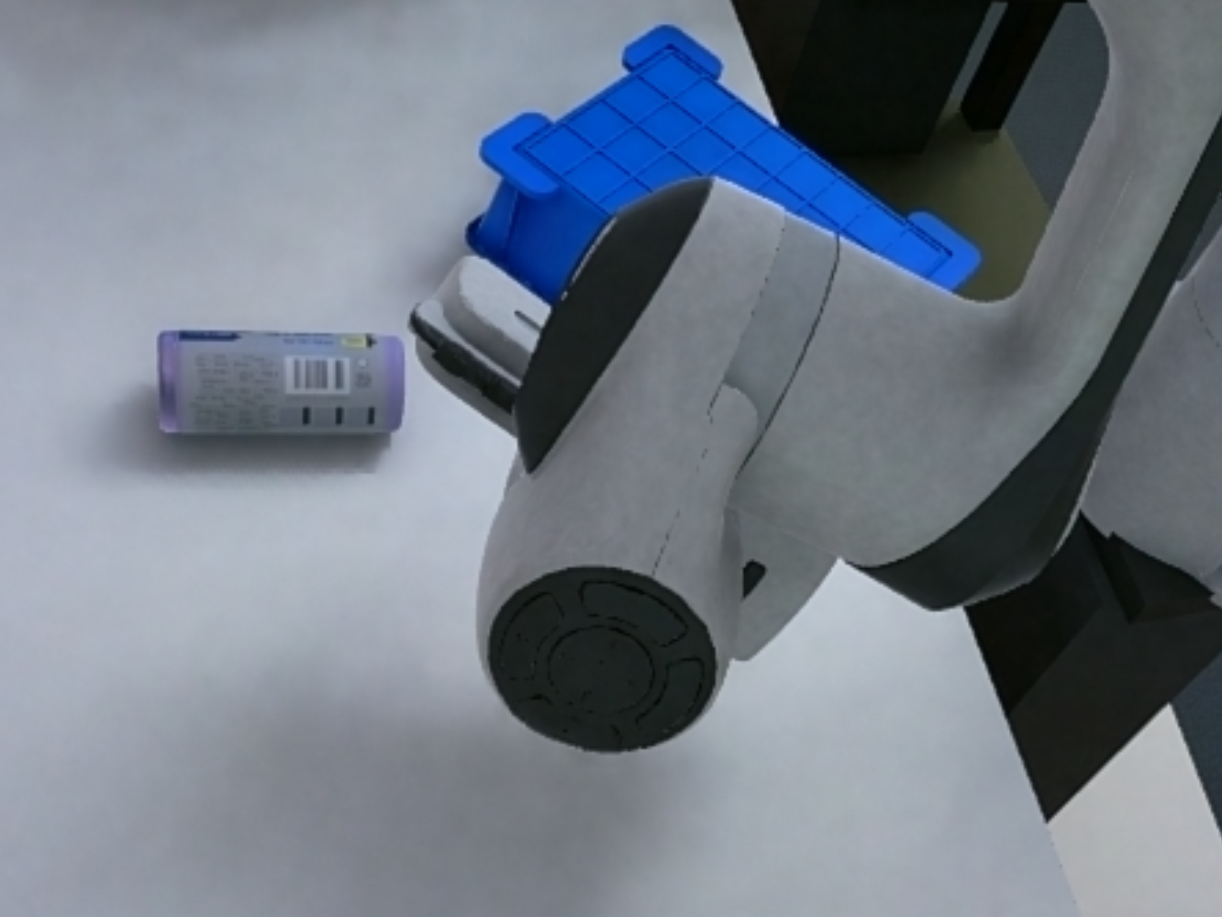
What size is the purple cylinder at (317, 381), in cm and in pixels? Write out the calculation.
Real span: about 11.0 cm
Edge pixels: (160, 381), (404, 381)
Apparent span = 404 - 160 = 244 px
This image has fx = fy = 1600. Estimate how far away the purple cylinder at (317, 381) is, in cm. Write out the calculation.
Depth = focal length * real span / apparent span = 1600 * 11.0 / 244 = 72.1 cm
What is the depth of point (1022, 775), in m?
0.802
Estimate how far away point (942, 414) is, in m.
0.492
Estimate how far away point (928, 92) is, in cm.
124.4
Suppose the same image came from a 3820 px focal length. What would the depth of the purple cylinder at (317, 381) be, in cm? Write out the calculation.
Depth = focal length * real span / apparent span = 3820 * 11.0 / 244 = 172.2 cm
